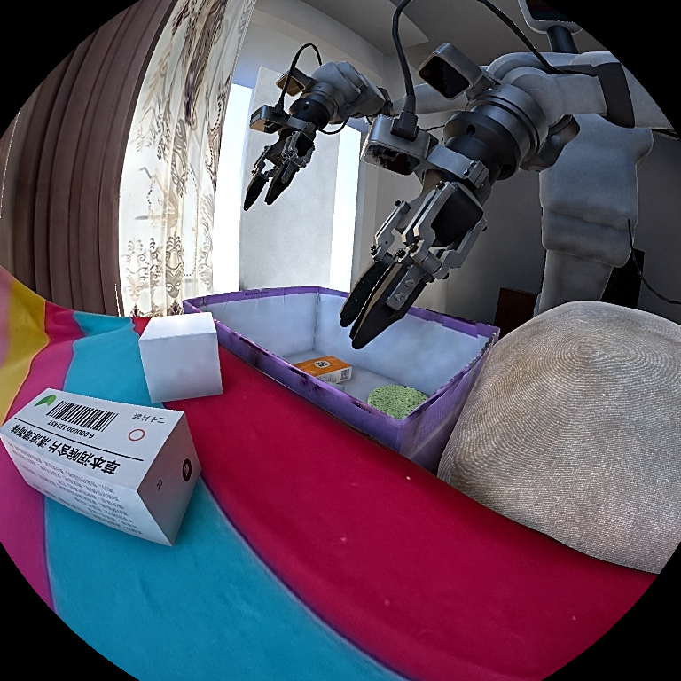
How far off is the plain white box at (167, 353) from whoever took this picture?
approximately 11.0 cm
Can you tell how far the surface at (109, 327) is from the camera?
approximately 20.9 cm
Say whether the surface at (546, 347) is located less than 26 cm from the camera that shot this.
yes
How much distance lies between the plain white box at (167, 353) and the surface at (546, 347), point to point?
approximately 19.7 cm
